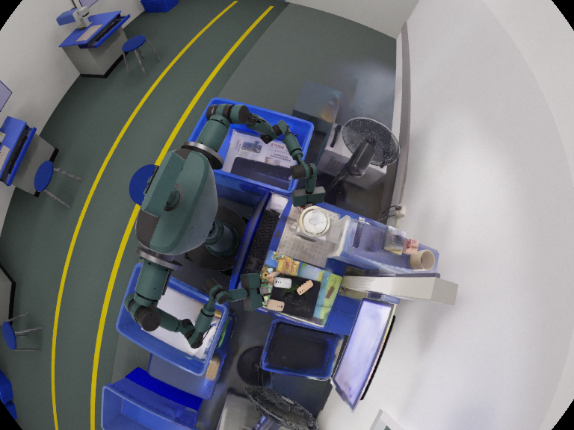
Is it the case that the blue keyboard tray at (245, 247) lies farther from the camera than the monitor at (359, 366)? yes
Depth check: which is nearer the camera, the colourful printed board at (325, 298) or the spot at pixel (189, 240)? the spot at pixel (189, 240)
dist the blue keyboard tray at (245, 247) to the colourful printed board at (325, 298)? roughly 51 cm
Quick one: depth of the black fan at (356, 132)? roughly 126 cm
Need to know if the spot at pixel (152, 303) is further from the camera than the spot at pixel (226, 346). no
How far from the camera would you say the spot at pixel (167, 146) is? roughly 202 cm
Does the gap between the lens and the spot at pixel (109, 299) exceed 250 cm? no
please estimate depth for the spot at pixel (210, 264) roughly 158 cm
